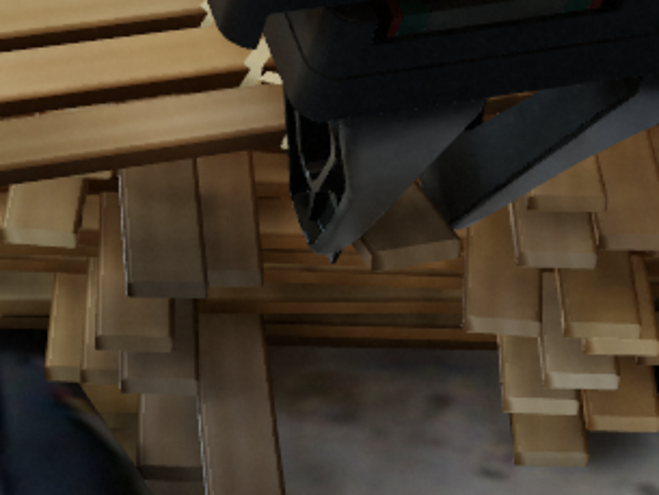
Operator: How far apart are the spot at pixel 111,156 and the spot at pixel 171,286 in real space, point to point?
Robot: about 0.109 meters
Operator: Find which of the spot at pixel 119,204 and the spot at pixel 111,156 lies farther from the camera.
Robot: the spot at pixel 119,204
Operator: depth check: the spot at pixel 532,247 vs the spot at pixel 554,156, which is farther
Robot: the spot at pixel 532,247
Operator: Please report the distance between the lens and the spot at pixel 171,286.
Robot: about 0.715 meters
